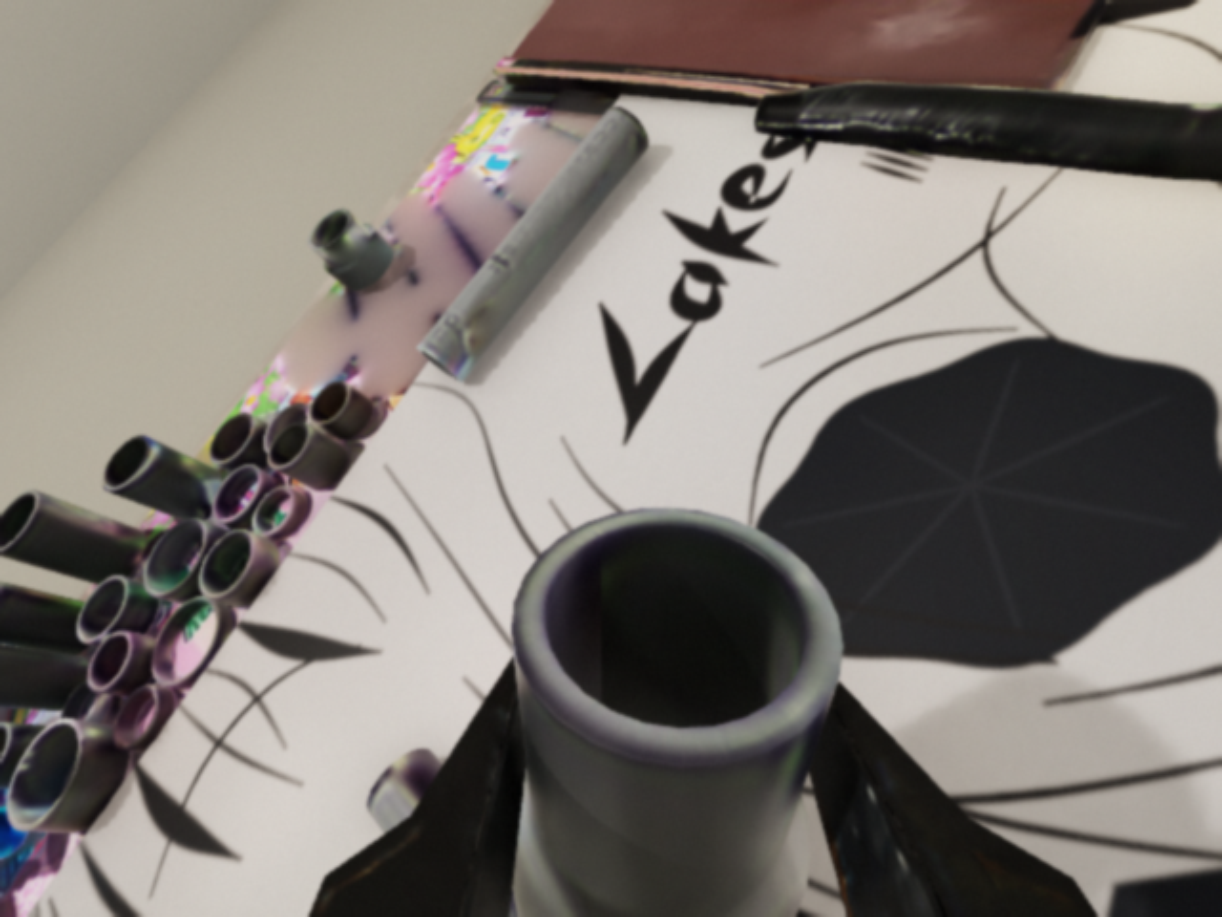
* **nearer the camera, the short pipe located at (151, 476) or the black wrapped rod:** the black wrapped rod
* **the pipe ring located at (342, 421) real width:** 1.0 inches
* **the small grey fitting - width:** 1.5 inches
